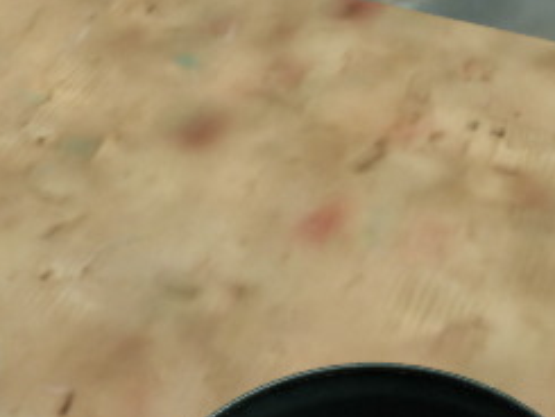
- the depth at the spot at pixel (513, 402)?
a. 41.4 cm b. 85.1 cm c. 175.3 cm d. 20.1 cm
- d.
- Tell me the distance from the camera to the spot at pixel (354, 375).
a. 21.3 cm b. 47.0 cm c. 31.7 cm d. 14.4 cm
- a.
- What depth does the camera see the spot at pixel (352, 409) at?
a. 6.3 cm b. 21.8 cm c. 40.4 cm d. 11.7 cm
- b.
